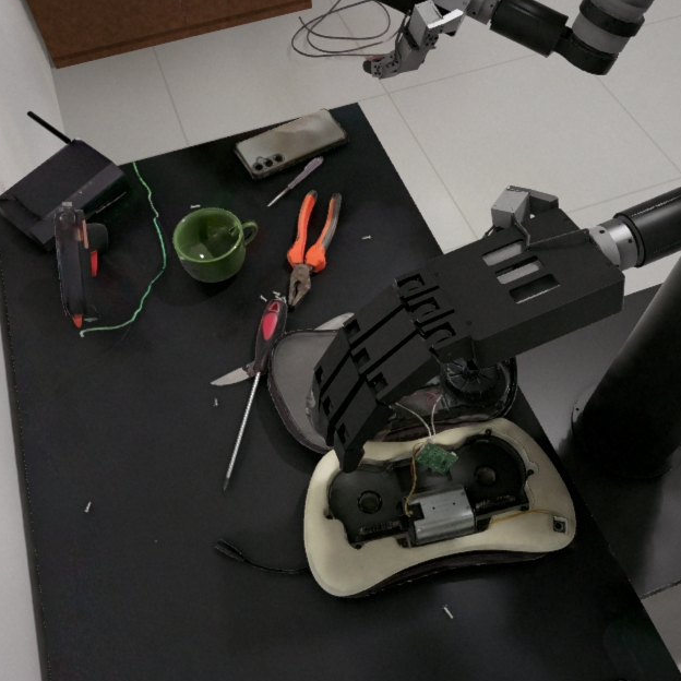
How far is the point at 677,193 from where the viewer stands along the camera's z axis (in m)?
0.57

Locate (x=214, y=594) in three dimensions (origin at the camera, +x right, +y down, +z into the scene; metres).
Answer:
(-0.138, 0.278, 0.749)

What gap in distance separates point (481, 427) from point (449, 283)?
0.27 m

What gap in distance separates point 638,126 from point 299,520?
2057mm

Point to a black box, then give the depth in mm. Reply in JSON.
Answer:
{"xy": [38, 194], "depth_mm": 1024}

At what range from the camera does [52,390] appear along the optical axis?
2.908 ft

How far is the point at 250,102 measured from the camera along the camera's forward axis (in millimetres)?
2404

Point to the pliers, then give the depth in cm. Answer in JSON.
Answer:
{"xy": [302, 283], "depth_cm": 94.9}

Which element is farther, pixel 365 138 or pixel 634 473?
pixel 634 473

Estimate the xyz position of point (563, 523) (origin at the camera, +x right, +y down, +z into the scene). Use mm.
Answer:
(240, 197, 735)

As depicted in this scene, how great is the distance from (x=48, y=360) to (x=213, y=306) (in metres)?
0.23

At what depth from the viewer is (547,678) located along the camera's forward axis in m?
0.70

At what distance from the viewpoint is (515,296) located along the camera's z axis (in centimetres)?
57.2

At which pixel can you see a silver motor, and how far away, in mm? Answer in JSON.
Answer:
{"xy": [457, 515], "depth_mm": 724}

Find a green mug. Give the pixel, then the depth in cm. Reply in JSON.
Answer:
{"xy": [202, 246], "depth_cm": 98.8}

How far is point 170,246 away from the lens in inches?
39.70

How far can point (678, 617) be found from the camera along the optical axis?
1.49 m

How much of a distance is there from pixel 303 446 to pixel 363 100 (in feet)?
6.03

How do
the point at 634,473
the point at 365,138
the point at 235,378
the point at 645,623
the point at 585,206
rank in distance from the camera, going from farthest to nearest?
the point at 585,206 > the point at 634,473 > the point at 365,138 > the point at 235,378 > the point at 645,623

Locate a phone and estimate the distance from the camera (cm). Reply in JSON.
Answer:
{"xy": [258, 159], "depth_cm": 108.2}

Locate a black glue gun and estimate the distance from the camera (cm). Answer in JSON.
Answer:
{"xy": [69, 230], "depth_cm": 87.7}

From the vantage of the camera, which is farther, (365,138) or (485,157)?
(485,157)

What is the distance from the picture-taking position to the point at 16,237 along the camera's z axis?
1.02 m
